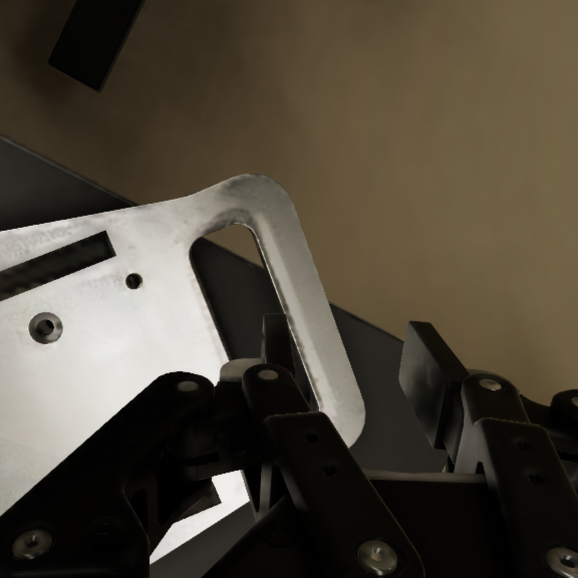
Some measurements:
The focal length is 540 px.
Q: Q: in the gripper's frame, how should the end effector translate to align with the surface at (266, 200)?
A: Shift it 23mm to the left and 36mm up.
Q: how far is the hand from the surface at (107, 284) at the finger tips
A: About 94mm straight-line.
Q: whats the distance to the surface at (19, 320) from the gripper fingers
A: approx 123mm
Q: How far away along the pointing direction is the surface at (266, 200) from the gripper fingertips?
A: Estimated 55mm.
